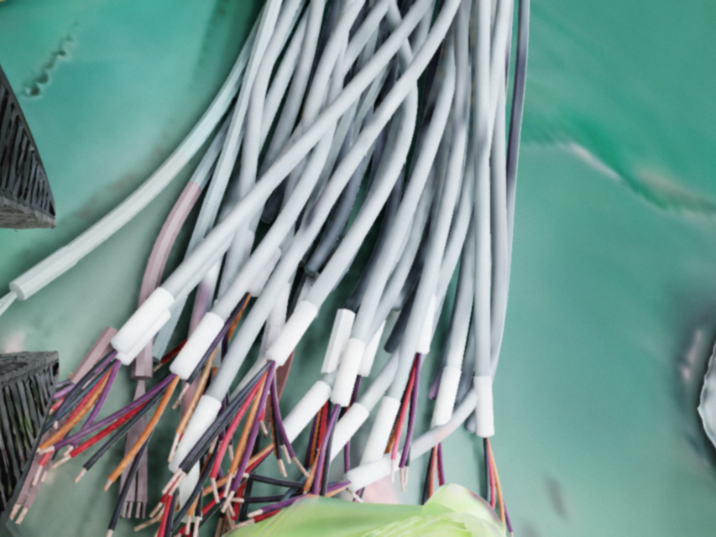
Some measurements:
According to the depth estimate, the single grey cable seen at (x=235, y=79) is 14.9in from the camera.
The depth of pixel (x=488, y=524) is 8.1in.
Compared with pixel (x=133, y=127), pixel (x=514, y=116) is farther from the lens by 2.9in.
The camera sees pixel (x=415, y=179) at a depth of 14.9in.
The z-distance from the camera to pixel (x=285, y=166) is 13.9in.
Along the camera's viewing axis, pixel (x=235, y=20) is 15.7in out.
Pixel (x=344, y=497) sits 13.7in from the camera.
